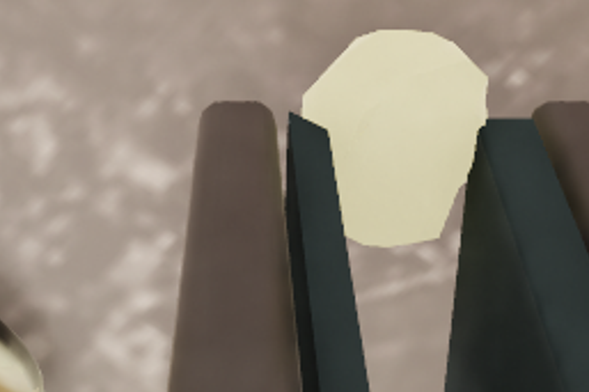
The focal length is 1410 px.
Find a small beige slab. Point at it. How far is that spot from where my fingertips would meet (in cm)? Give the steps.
Where the fingertips would meet: pixel (389, 274), depth ≈ 8.0 cm
Small beige slab: pixel (395, 92), depth ≈ 7.2 cm
Ahead = object depth - fingertip depth = 7.2 - 8.0 = -0.8 cm
Right of the fingertips ≈ -0.1 cm
Down from the fingertips ≈ -1.1 cm
Straight-line distance = sqrt(ahead^2 + right^2 + down^2) = sqrt((-0.8)^2 + (-0.1)^2 + (-1.1)^2) = 1.4 cm
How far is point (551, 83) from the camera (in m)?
0.11
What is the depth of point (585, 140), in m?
0.07
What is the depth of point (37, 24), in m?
0.10
